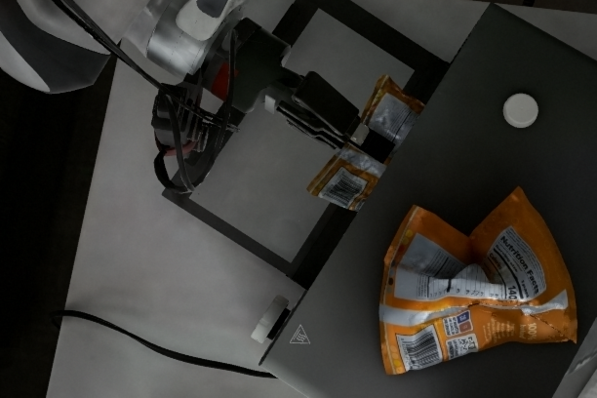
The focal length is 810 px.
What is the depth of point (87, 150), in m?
1.65
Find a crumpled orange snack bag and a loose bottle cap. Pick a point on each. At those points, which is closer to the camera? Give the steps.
Crumpled orange snack bag: pixel (434, 308), depth ≈ 57.8 cm
Loose bottle cap: pixel (526, 105), depth ≈ 65.4 cm
Comparison: 57.8 < 65.4
Closer to the camera: crumpled orange snack bag
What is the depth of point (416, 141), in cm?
65.6
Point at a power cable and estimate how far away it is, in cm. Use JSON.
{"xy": [215, 365], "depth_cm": 77.4}
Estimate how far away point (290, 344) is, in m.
0.62
